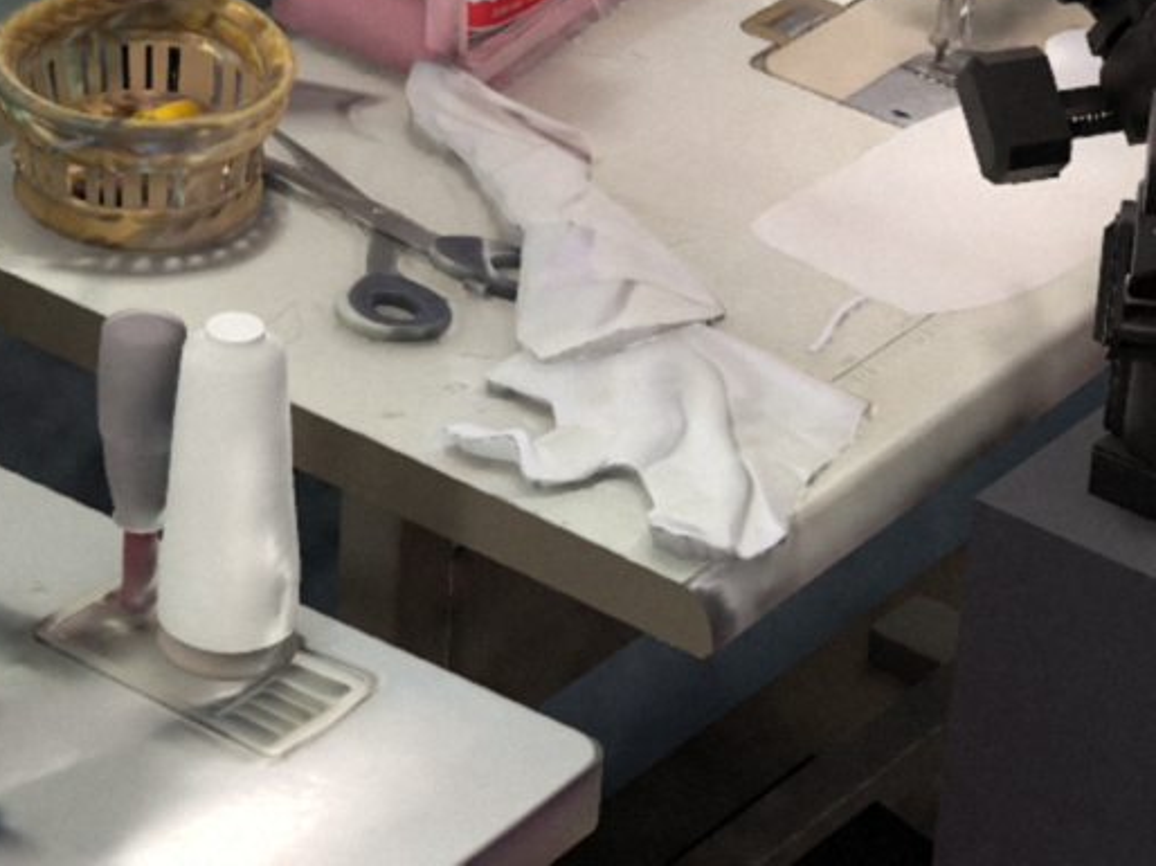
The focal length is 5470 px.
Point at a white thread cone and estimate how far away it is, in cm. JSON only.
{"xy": [212, 527], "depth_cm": 244.3}
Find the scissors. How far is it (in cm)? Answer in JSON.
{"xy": [473, 250], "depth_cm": 275.2}
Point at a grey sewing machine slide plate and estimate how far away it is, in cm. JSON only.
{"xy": [916, 102], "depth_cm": 292.5}
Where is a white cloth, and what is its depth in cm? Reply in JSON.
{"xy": [585, 257], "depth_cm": 271.8}
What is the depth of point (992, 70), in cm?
263.3
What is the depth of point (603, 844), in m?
3.60
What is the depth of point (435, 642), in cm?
282.8
